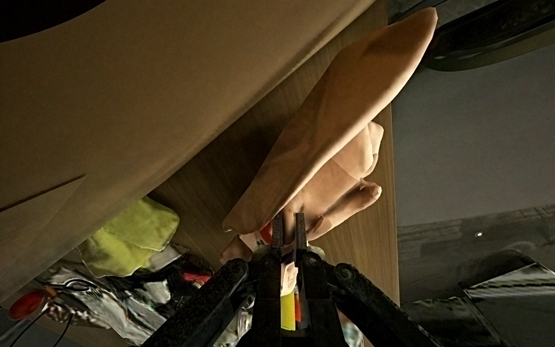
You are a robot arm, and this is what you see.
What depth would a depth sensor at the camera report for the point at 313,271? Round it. About 9 centimetres
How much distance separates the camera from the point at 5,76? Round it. About 1 centimetre
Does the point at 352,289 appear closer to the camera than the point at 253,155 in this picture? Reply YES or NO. YES
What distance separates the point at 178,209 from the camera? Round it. About 28 centimetres
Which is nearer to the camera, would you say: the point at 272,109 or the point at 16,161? The point at 16,161
